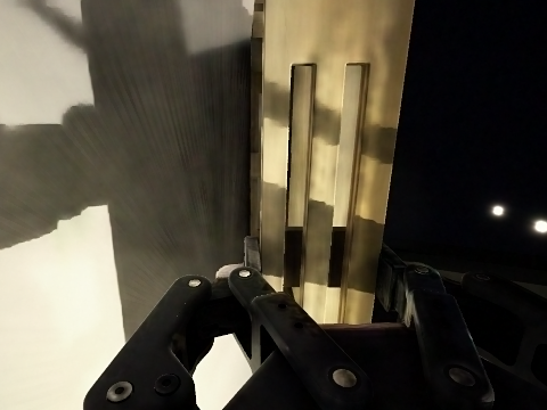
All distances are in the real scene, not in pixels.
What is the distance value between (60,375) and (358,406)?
0.201 metres

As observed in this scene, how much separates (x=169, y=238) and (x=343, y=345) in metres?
0.213

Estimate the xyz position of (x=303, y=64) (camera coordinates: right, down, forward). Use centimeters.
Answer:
(1.1, -5.5, 12.6)

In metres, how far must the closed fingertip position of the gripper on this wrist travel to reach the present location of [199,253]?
0.179

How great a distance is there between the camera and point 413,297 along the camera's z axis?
10.6 centimetres

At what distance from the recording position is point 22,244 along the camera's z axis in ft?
0.507

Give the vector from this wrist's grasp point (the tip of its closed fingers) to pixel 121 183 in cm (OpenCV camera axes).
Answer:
(-12.4, -3.9, 3.9)

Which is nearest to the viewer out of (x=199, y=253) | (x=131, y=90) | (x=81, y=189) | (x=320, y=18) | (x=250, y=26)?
(x=320, y=18)

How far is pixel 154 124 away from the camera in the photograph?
23.8 centimetres

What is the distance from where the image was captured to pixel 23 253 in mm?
156

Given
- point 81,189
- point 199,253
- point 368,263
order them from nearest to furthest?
point 368,263, point 81,189, point 199,253

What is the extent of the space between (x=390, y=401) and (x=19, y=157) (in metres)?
0.183

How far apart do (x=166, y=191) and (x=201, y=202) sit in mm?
56

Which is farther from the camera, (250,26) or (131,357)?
(250,26)

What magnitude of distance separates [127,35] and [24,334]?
19.2cm

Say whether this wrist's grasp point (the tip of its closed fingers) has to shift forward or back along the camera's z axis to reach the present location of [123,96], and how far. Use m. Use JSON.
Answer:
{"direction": "forward", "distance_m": 0.031}

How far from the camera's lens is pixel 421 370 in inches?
3.31

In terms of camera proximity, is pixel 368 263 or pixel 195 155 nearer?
pixel 368 263

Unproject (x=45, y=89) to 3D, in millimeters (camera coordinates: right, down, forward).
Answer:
(-120, -61, 156)

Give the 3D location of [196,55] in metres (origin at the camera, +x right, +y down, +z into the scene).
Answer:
(-0.069, -0.133, 0.278)

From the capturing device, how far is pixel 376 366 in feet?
0.278

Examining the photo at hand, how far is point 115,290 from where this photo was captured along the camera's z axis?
220 mm

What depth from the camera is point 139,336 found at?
86 millimetres

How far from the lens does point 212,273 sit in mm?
357

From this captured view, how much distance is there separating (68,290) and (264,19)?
0.604ft

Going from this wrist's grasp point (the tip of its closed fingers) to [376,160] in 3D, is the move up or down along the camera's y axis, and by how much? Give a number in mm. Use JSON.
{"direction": "up", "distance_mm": 43}

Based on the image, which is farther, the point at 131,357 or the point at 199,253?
the point at 199,253
